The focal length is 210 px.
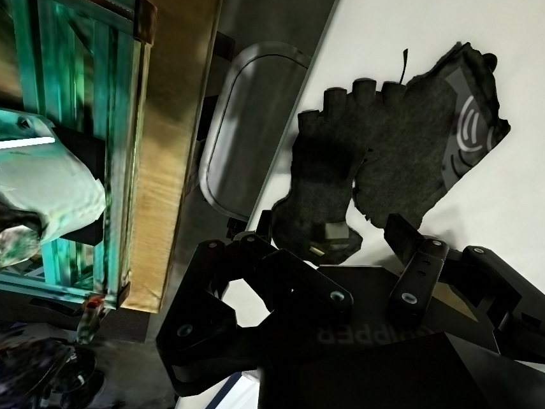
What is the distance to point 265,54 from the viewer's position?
413 millimetres

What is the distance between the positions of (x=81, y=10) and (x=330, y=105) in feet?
0.946

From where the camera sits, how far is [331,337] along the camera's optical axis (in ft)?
0.210

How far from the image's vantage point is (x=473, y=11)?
0.544ft

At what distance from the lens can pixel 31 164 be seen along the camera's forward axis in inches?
10.41

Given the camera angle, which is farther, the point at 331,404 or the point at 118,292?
the point at 118,292

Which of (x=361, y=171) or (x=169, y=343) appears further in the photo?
(x=361, y=171)

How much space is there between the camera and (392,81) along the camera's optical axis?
188mm

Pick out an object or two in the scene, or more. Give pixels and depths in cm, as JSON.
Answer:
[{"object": "black glove", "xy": [338, 127], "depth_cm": 19.5}]

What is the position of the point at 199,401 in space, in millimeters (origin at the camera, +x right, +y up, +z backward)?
(-144, -398, -424)

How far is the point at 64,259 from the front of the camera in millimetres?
405

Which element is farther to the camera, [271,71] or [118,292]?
[118,292]

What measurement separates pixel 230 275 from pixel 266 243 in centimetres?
2.6

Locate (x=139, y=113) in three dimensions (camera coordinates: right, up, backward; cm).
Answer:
(-18.1, 12.4, -32.9)

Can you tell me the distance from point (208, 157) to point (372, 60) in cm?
37.0

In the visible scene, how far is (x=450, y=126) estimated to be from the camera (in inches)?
7.45

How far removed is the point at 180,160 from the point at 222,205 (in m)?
0.172

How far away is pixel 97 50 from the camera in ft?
0.916
